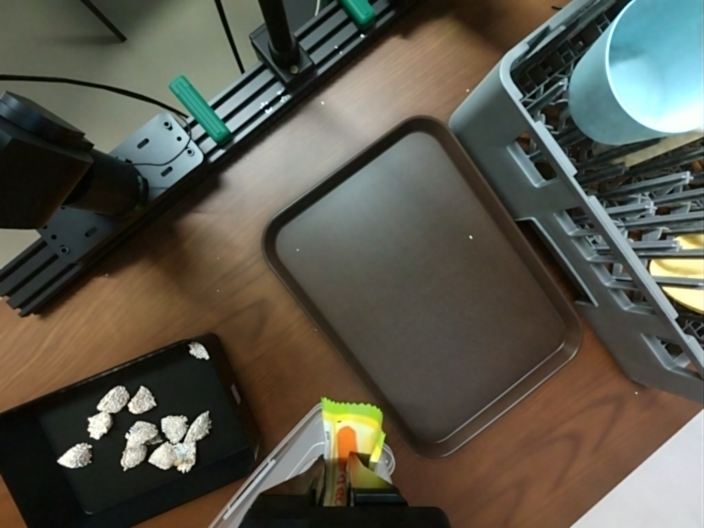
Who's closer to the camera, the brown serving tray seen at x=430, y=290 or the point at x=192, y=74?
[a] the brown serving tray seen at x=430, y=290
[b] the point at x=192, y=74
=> a
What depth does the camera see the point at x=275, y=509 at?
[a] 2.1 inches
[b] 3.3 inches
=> b
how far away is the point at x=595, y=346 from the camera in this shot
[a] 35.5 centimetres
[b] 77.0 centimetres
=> a
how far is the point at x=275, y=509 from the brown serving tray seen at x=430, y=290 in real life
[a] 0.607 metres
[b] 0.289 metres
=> b
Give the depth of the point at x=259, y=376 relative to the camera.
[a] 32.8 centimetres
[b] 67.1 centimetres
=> a
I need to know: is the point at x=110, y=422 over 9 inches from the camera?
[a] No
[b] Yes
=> b
